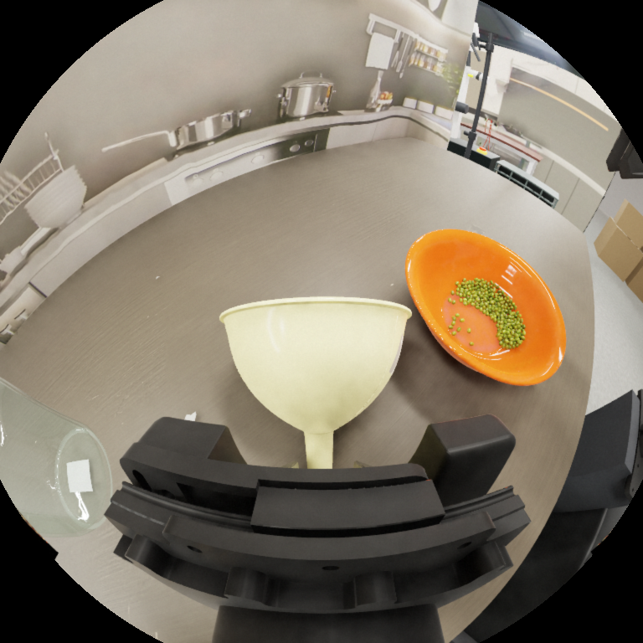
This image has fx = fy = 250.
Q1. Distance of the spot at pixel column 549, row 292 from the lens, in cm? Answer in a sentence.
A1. Seen from the camera, the spot at pixel column 549, row 292 lies at a depth of 17.6 centimetres.

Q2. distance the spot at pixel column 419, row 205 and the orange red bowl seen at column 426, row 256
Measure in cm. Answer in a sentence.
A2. The direct distance between the spot at pixel column 419, row 205 and the orange red bowl seen at column 426, row 256 works out to 20.7 centimetres.

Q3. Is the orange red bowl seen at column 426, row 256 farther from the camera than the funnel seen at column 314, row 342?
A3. yes

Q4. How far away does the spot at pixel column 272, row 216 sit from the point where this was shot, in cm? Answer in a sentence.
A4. The depth of the spot at pixel column 272, row 216 is 33.2 centimetres.

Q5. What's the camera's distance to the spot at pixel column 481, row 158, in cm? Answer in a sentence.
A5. The depth of the spot at pixel column 481, row 158 is 121.1 centimetres.

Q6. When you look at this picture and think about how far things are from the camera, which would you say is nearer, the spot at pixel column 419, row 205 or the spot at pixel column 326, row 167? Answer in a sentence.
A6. In this photo, of the spot at pixel column 419, row 205 and the spot at pixel column 326, row 167, the one closer to the camera is the spot at pixel column 419, row 205.

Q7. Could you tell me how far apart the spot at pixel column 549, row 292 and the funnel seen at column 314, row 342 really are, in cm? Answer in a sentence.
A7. The real-world distance between the spot at pixel column 549, row 292 and the funnel seen at column 314, row 342 is approximately 25.3 centimetres.

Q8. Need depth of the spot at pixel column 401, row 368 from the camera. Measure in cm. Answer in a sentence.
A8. The spot at pixel column 401, row 368 is at a depth of 19.8 centimetres.

